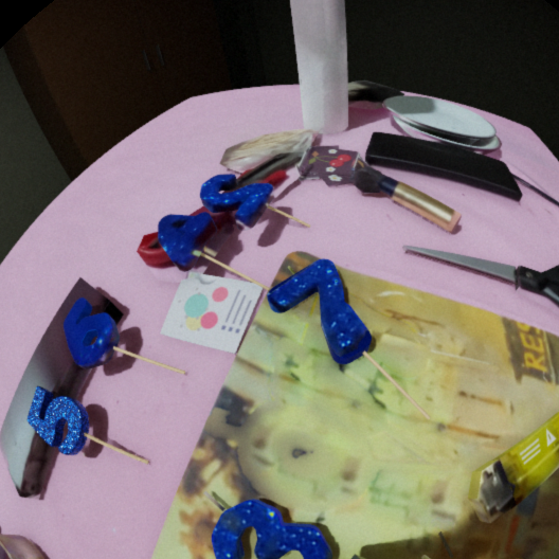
What distance is the spot at (218, 552) from the camera at?
About 77 mm

Distance of the black rectangular slab located at (406, 156) from the lens?
About 248 mm

How far away from the viewer does the white plate located at (466, 129) sit?
About 291 mm

which is deeper the blue glitter number seven located at (328, 286) or the white paper towel roll located at (323, 107)
The white paper towel roll

The spot at (239, 508) is how far from the camera?
About 90 mm

Depth reading at the spot at (456, 500)?
About 81 mm

Which is farther out, the spot at (98, 337) or the spot at (232, 509)?
The spot at (98, 337)

How far is the spot at (264, 395) from me, looking through this camera?
About 132 mm

